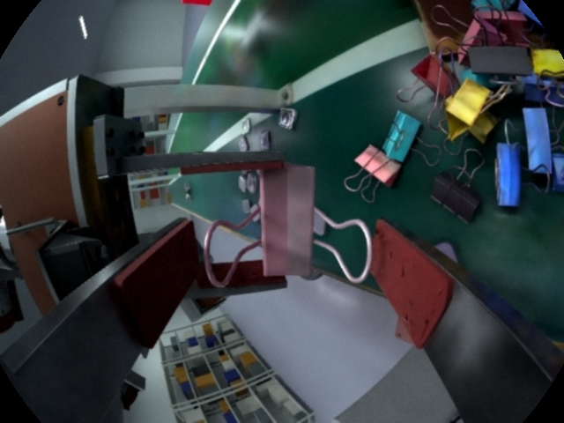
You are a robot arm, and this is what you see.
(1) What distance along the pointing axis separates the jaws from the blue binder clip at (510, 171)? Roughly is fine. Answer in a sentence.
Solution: The fingertips would come level with the blue binder clip at (510, 171) after a forward move of 2 inches.
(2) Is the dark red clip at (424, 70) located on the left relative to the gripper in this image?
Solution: Nope
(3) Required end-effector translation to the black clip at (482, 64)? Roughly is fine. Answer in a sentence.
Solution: I can touch the black clip at (482, 64) with my fingertips by moving 6 inches to the right, 4 inches up and 2 inches forward.
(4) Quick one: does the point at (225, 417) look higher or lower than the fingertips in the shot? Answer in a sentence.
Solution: The point at (225, 417) is lower in the shot.
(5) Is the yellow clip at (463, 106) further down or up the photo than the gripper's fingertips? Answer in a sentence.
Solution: The yellow clip at (463, 106) is further up in the photo.
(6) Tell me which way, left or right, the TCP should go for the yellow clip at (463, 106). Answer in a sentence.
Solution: In the photo, the yellow clip at (463, 106) is found to the right of the gripper.
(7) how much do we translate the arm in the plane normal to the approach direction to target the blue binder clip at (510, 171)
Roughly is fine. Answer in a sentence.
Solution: The end effector points straight at the blue binder clip at (510, 171) after shifting 7 inches to the right and 1 inch up.
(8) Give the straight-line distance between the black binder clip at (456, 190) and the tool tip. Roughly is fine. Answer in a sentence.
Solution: The separation between the fingertips and the black binder clip at (456, 190) measures 7 inches.
